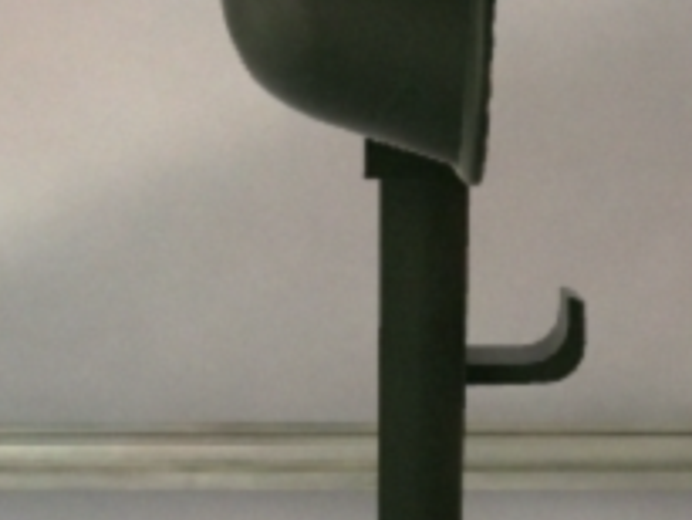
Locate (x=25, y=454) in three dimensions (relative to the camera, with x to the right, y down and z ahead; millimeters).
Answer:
(-175, 107, 620)

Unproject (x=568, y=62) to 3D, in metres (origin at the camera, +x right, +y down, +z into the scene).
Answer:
(0.110, -0.096, 0.559)

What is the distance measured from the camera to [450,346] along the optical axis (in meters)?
0.150

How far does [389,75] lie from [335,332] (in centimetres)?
51.0

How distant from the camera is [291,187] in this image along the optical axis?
590 mm

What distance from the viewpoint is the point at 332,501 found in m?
0.616

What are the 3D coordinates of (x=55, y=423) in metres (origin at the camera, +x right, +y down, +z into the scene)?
(-0.163, 0.093, 0.640)

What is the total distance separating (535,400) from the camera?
62.7 cm

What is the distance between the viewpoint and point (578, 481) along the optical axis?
2.000ft

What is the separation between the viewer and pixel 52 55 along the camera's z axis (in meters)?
0.572

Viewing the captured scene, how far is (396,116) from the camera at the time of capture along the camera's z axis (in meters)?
0.116

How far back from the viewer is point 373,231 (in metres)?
0.596

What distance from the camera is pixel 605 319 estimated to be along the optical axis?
23.89 inches
